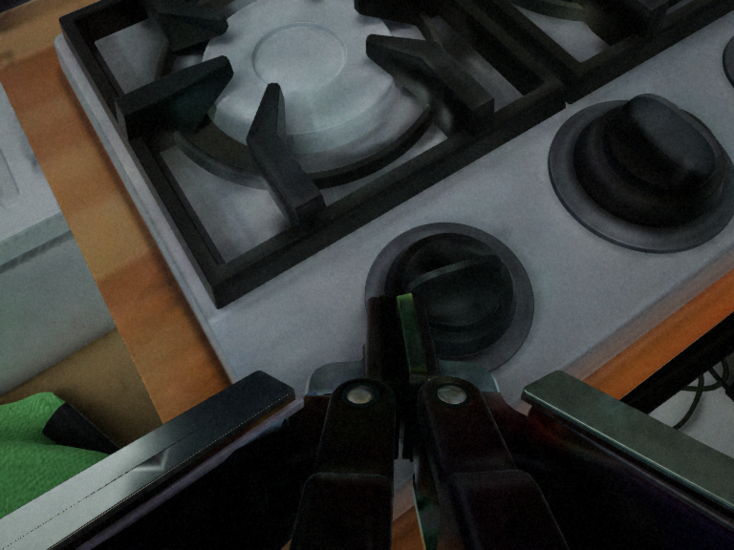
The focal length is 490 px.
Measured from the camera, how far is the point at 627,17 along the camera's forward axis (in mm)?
177

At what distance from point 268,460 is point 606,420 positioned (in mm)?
53

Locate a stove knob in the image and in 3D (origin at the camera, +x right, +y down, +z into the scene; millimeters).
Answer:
[622,153], at (78, -37, 149)

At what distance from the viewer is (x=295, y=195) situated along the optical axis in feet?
0.462

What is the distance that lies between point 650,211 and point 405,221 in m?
0.074

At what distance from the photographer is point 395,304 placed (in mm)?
123

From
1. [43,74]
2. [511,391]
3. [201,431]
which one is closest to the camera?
[201,431]

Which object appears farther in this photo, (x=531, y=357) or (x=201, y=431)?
(x=531, y=357)

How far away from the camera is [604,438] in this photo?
0.073 m

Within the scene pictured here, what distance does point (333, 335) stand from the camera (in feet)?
0.471

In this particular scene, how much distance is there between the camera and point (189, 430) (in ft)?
0.242

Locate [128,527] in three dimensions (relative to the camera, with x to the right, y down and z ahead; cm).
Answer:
(-3.1, 3.3, 6.3)

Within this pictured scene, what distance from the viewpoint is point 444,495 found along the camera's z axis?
0.221 feet

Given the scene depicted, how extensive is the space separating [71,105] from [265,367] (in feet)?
0.478

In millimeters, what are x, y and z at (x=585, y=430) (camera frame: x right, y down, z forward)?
(33, 24, 75)

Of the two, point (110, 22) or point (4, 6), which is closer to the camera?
point (110, 22)

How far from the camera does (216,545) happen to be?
85 mm

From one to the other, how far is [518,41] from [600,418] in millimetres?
155
